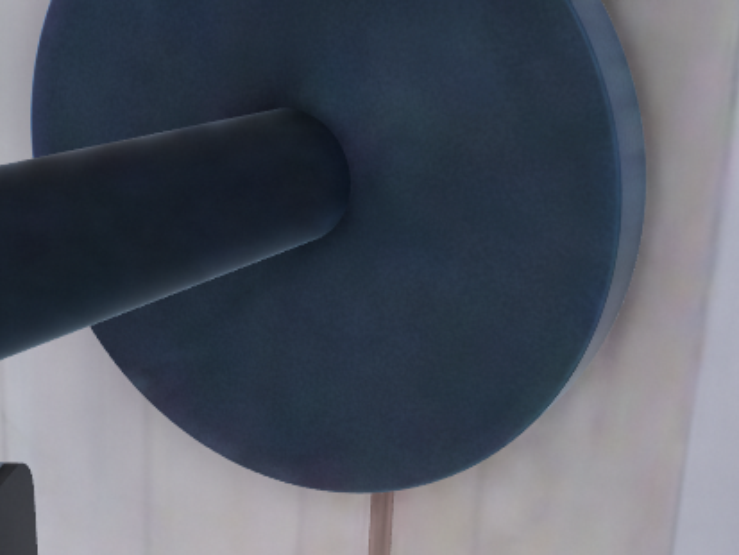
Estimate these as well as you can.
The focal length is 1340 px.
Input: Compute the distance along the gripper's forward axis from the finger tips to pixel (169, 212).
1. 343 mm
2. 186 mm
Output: 1
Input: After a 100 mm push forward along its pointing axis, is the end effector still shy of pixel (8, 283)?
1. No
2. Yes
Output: 2
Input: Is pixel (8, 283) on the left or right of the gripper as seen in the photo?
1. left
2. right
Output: 1
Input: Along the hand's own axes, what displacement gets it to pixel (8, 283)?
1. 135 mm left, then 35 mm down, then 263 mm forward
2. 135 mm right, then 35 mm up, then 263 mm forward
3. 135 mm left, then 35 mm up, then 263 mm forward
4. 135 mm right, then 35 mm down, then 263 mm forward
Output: 1
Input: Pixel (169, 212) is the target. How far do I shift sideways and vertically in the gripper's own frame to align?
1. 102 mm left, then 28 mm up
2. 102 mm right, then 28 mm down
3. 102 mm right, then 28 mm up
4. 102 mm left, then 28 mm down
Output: 4
